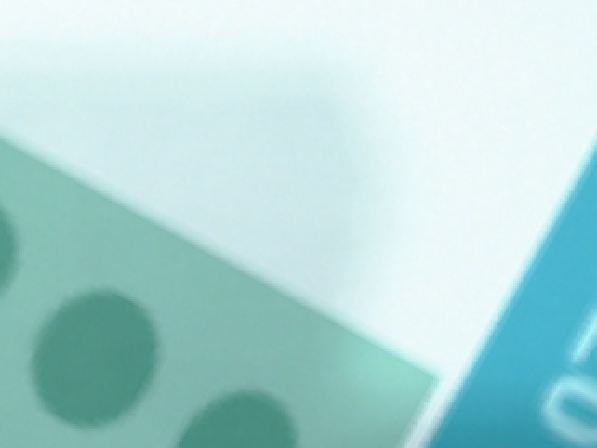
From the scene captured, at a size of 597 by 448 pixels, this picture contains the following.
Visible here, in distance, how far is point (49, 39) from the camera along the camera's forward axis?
94 mm

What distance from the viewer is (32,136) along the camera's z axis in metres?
0.09

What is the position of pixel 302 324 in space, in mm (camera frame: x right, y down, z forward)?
(0, 8, 96)

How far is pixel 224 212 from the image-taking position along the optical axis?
9.5 cm

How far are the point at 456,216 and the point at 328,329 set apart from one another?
14 mm

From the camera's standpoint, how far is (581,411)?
0.10 m

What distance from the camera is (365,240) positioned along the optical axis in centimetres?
9.7

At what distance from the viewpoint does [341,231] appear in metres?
0.10

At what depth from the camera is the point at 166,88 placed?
95 millimetres

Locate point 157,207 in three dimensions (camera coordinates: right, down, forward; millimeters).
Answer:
(-11, -1, 95)

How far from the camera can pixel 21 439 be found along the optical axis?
3.68 inches

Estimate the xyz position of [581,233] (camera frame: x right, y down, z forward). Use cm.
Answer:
(2.3, 0.1, 9.9)

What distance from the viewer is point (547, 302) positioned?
9.8 centimetres
